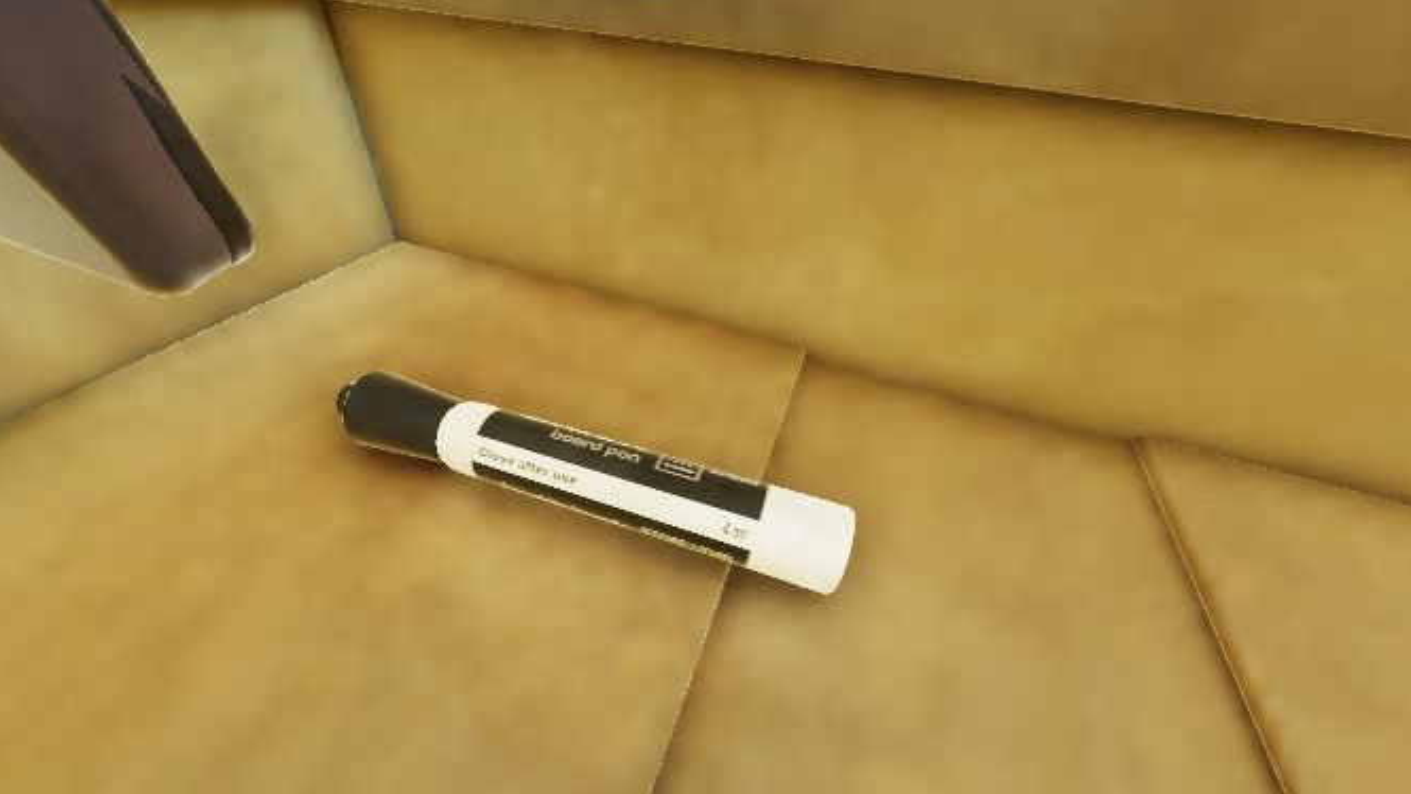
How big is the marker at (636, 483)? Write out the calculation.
Real size: about 9.0 cm
Edges: (443, 419), (848, 554)
Apparent size = sqrt((848 - 443)^2 + (554 - 419)^2) = 427 px
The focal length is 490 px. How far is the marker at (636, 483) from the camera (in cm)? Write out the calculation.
Depth = focal length * real size / apparent size = 490 * 9.0 / 427 = 10.3 cm
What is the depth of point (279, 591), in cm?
9.4
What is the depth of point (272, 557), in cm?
9.9
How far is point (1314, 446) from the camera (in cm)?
13.5
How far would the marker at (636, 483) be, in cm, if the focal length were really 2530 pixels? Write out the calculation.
Depth = focal length * real size / apparent size = 2530 * 9.0 / 427 = 53.3 cm
